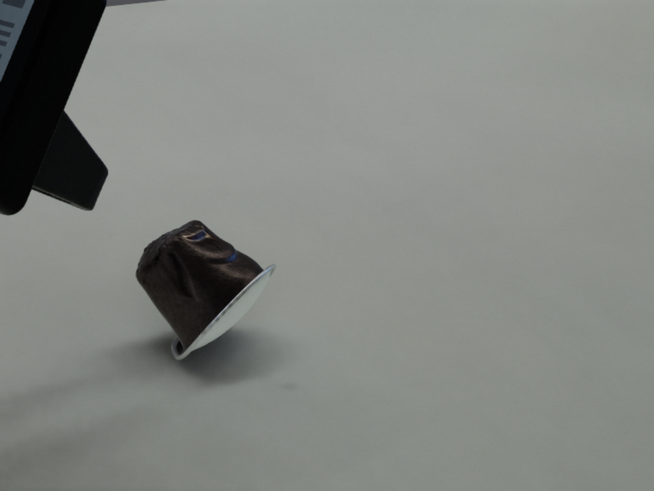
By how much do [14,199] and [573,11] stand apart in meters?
0.602

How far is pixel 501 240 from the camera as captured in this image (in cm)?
57.4

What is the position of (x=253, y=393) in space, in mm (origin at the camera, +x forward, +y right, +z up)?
(456, -19, -39)

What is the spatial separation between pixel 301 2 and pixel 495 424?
1.490 ft

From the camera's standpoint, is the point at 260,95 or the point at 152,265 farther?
the point at 260,95

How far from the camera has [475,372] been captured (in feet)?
1.567

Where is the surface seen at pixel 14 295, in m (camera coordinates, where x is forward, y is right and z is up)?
(0.505, -0.091, -0.015)

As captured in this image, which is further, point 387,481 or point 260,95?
point 260,95

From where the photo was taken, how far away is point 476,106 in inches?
28.29

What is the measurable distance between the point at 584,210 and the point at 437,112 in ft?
0.380

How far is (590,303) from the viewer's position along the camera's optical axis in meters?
0.530

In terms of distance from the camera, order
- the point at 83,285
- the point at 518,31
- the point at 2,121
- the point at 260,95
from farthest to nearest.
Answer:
the point at 518,31 → the point at 260,95 → the point at 83,285 → the point at 2,121

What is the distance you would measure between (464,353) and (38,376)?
119mm

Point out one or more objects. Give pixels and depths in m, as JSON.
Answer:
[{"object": "dark brown coffee capsule", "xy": [194, 301], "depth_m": 0.461}]

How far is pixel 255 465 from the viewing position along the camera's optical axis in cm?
42.0

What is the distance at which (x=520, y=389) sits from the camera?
1.541 feet

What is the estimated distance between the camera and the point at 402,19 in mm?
849

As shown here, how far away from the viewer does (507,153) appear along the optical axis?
66.2cm
